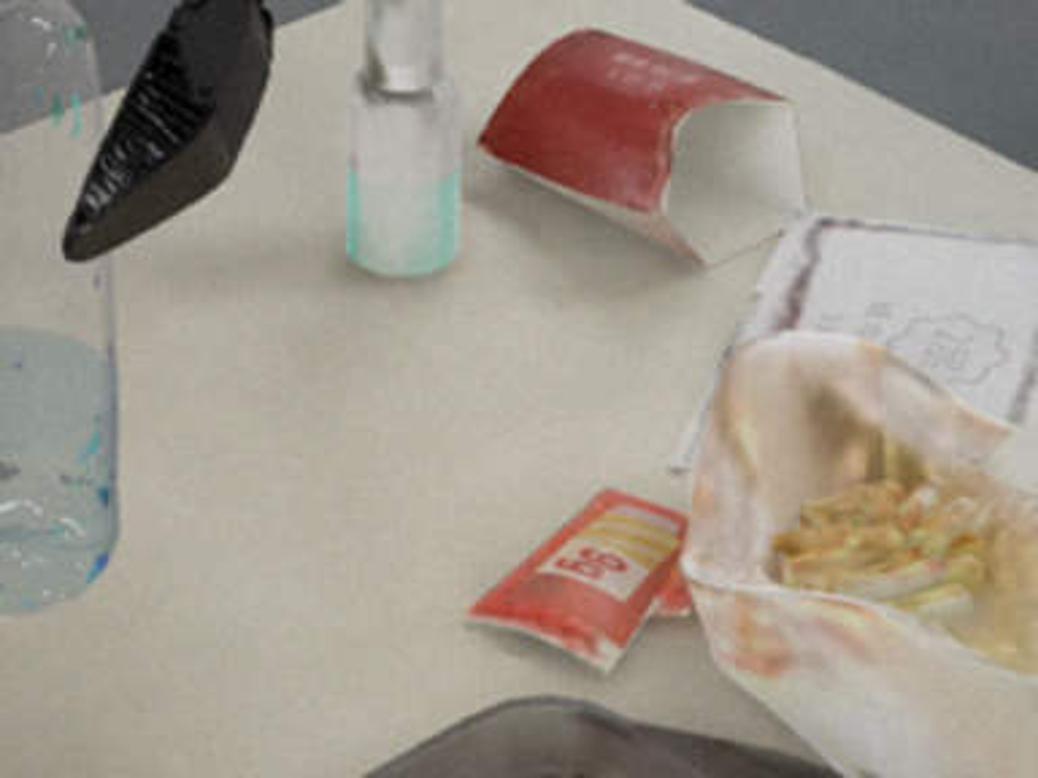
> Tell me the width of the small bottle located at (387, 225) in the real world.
Approx. 0.04 m.
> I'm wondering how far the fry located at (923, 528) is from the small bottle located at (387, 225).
Approx. 0.26 m.
